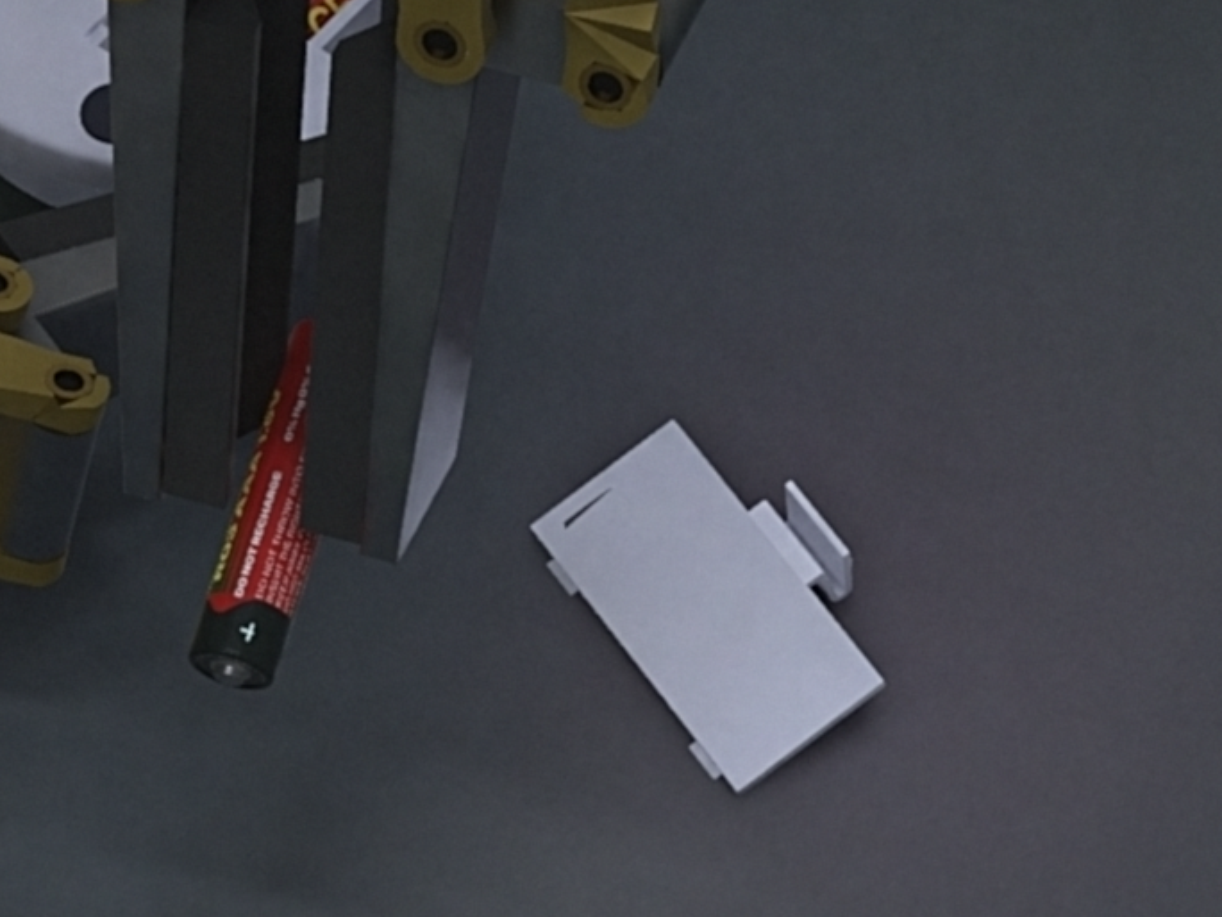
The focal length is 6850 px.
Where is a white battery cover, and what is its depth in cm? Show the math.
Pixel: (688, 597)
Opposite edges: (636, 662), (821, 517)
Size in pixels = √((821 − 636)² + (662 − 517)²) = 235 px
Actual size ≈ 3.0 cm
Depth = focal length × actual size ÷ size in pixels = 6850 × 3.0 ÷ 235 = 87.4 cm
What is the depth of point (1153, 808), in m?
0.866
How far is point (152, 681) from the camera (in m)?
0.883
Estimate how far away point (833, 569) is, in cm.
88.4
